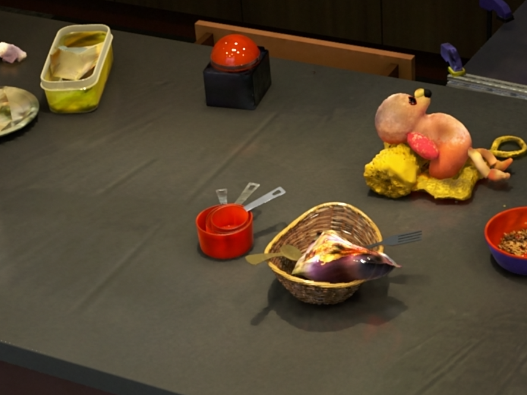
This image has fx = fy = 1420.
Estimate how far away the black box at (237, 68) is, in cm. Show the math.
Real span ≈ 13.3 cm
Edges: (234, 108), (240, 35)
Span in pixels = √((240 - 234)² + (108 - 35)²) = 73 px
Depth = focal length · real span / span in pixels = 1420 · 13.3 / 73 = 258.7 cm
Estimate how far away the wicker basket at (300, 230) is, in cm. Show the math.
Real span ≈ 14.7 cm
Edges: (276, 235), (371, 221)
Span in pixels = √((371 - 276)² + (235 - 221)²) = 96 px
Depth = focal length · real span / span in pixels = 1420 · 14.7 / 96 = 217.4 cm
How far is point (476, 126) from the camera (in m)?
2.50
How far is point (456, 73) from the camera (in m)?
2.76
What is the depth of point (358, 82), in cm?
266.2
